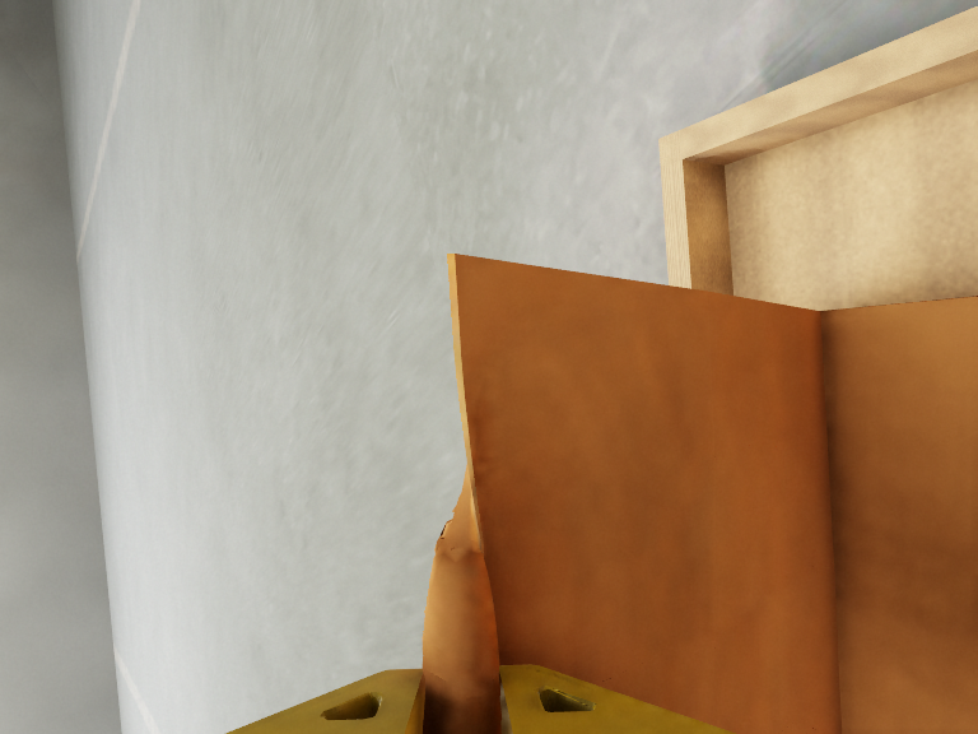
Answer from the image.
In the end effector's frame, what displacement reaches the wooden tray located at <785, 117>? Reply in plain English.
7.5cm to the right, 6.6cm up and 10.8cm forward, relative to the hand.
